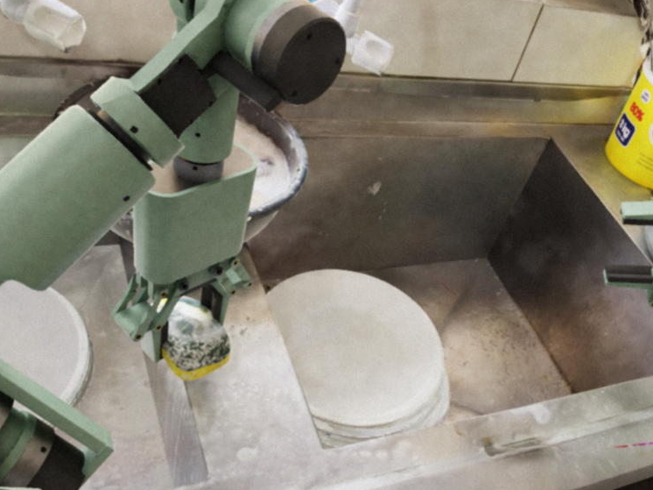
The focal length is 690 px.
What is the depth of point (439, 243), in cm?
133.6
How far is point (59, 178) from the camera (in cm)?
37.5
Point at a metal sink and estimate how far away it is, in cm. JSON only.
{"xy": [186, 464], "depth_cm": 71.1}
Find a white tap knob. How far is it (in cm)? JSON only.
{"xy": [41, 19], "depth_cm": 66.3}
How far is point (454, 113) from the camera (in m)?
1.155
